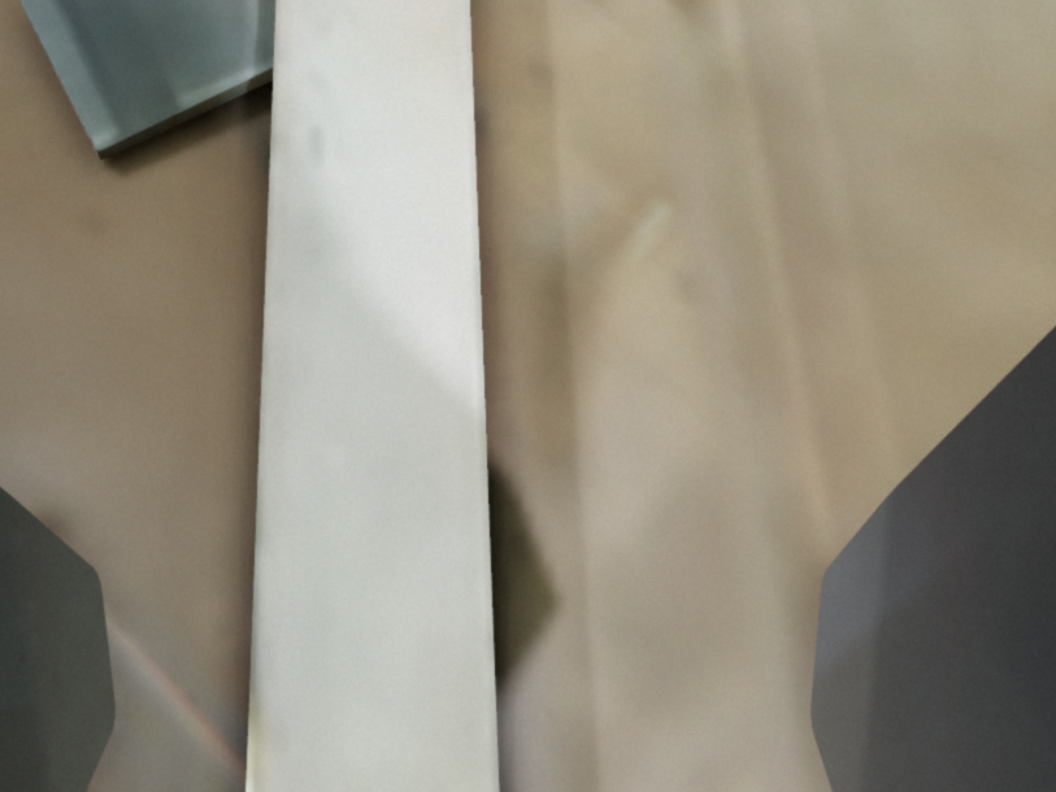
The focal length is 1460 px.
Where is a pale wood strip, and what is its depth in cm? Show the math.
Pixel: (408, 590)
Opposite edges: (261, 384), (484, 384)
Apparent size = 484 − 261 = 223 px
True size ≈ 2.1 cm
Distance = focal length × true size ÷ apparent size = 1460 × 2.1 ÷ 223 = 13.7 cm
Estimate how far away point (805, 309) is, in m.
0.15
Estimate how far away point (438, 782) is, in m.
0.12
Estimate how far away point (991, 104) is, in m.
0.16
